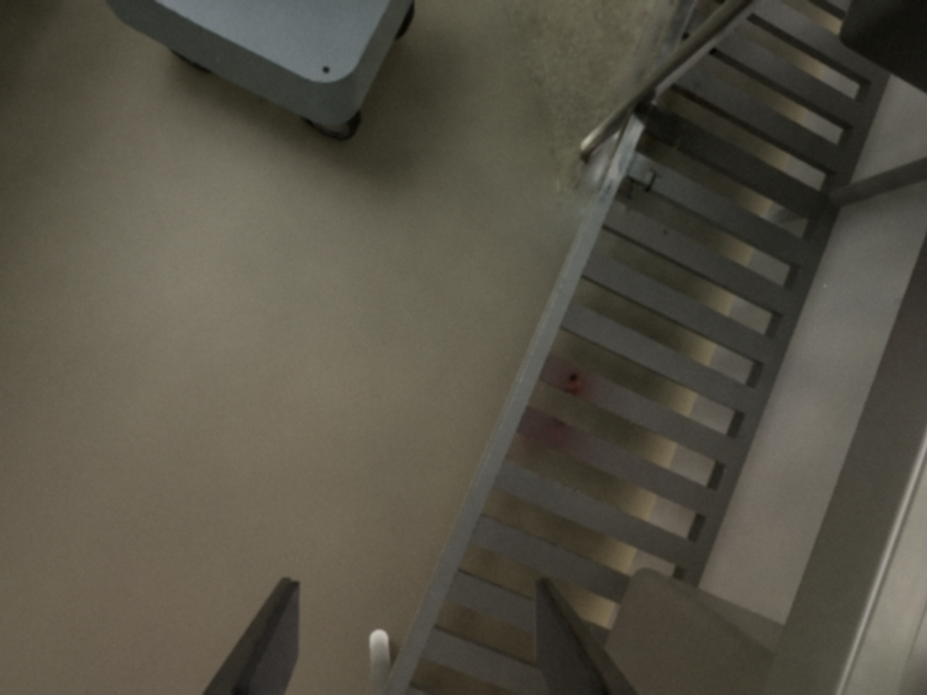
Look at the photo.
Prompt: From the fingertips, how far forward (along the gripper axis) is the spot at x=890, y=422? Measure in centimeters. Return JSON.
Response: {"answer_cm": 8.1}

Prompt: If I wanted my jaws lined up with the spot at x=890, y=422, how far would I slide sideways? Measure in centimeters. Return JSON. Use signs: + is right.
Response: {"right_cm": 27.6}

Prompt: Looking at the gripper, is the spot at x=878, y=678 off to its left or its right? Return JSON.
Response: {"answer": "right"}

